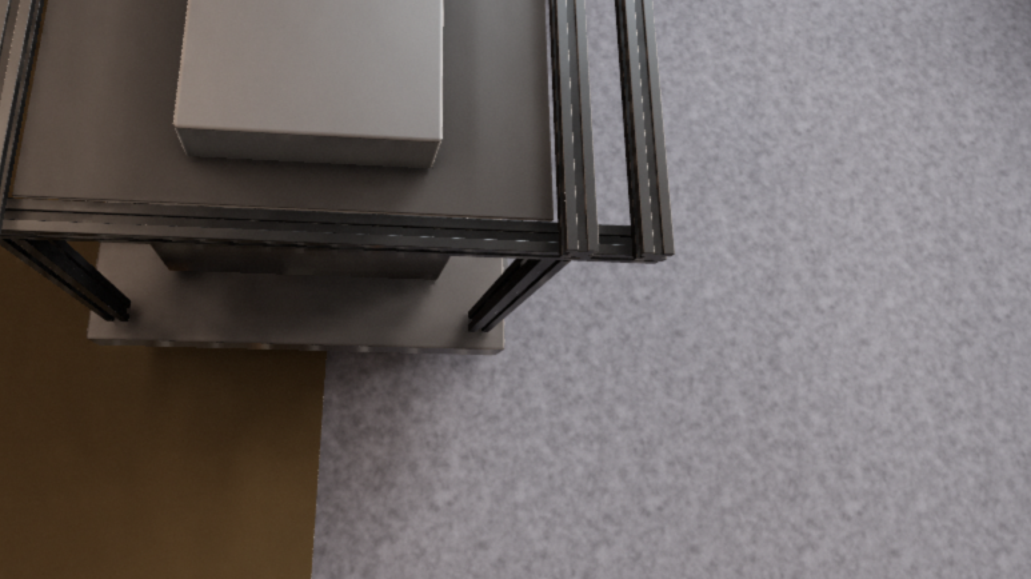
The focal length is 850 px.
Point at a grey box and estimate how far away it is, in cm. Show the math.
Position in the image: (292, 64)
Edge pixels: (186, 15), (442, 28)
Span in the image = √((442 − 186)² + (28 − 15)²) = 256 px
Real span ≈ 22.9 cm
Depth = focal length × real span ÷ span in the image = 850 × 22.9 ÷ 256 = 76.0 cm
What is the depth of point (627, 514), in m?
1.410
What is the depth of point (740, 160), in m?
1.657
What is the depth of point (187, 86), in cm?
73.1
